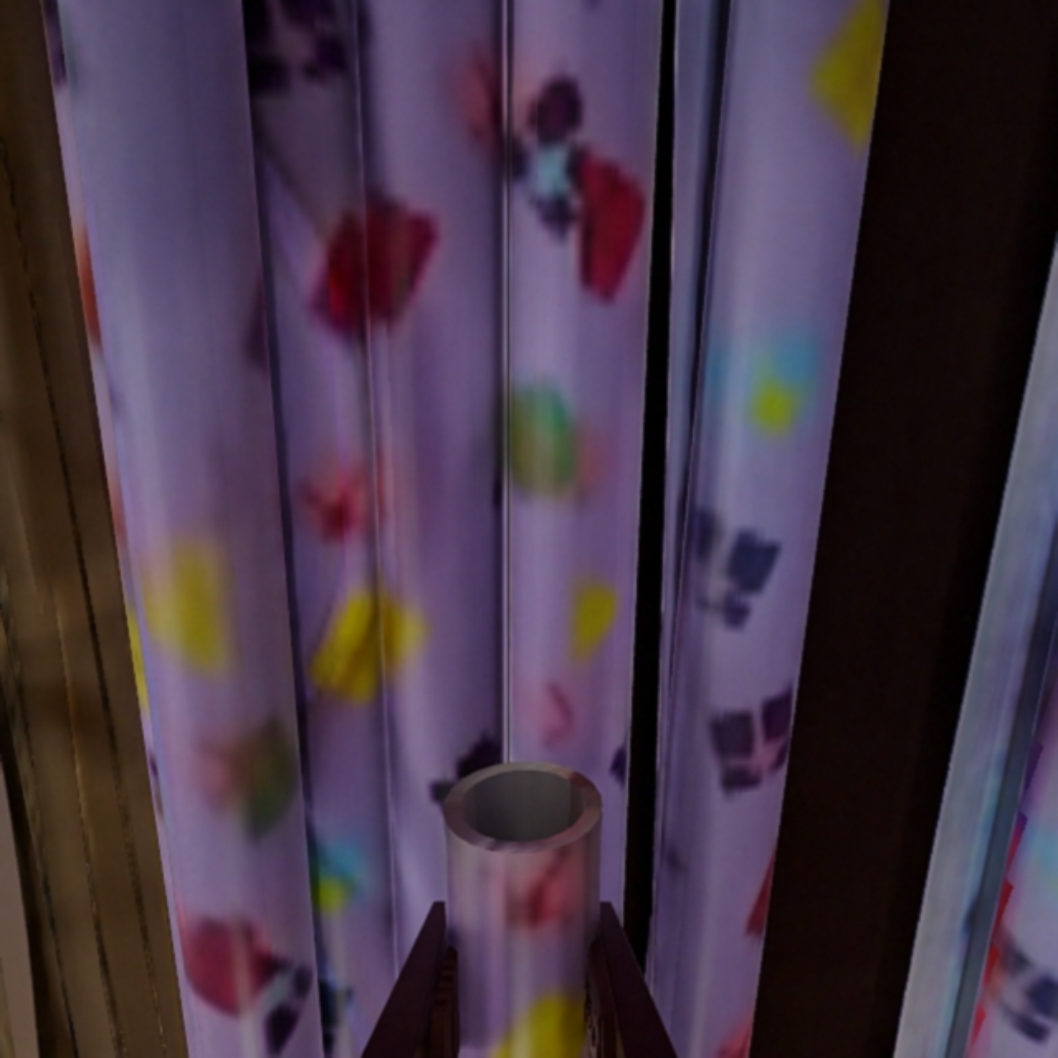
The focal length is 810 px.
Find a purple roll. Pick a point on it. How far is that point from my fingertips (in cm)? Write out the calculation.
Where the fingertips would meet: pixel (522, 959), depth ~ 16.4 cm
Purple roll: pixel (412, 96), depth ~ 14.7 cm
Ahead = object depth - fingertip depth = 14.7 - 16.4 = -1.7 cm
Right of the fingertips ~ -2.0 cm
Down from the fingertips ~ -16.6 cm
Straight-line distance = sqrt(ahead**2 + right**2 + down**2) = sqrt((-1.7)**2 + (-2.0)**2 + (-16.6)**2) = 16.8 cm
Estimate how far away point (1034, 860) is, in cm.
20.0
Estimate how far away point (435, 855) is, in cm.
18.9
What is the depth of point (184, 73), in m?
0.127
